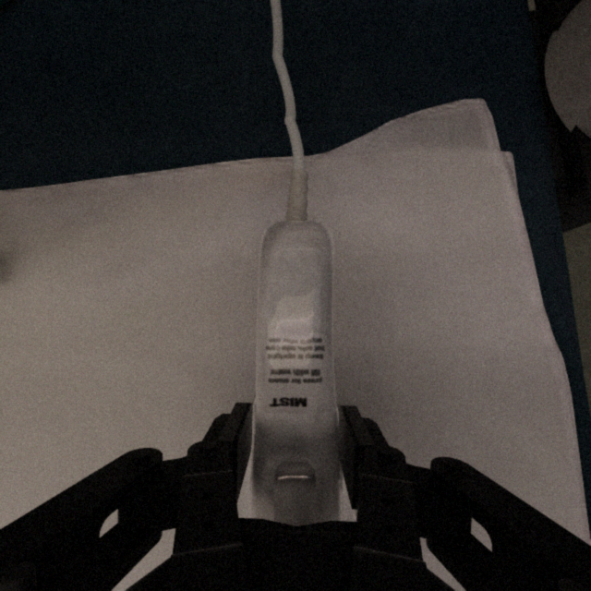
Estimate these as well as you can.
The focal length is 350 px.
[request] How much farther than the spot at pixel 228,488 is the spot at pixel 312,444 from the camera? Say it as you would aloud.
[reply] forty-two millimetres
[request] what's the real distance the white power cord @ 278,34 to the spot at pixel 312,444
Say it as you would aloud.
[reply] two hundred twenty-four millimetres
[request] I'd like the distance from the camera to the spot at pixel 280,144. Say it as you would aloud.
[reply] two hundred sixty-one millimetres
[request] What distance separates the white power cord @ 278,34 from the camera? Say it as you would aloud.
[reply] two hundred eight millimetres
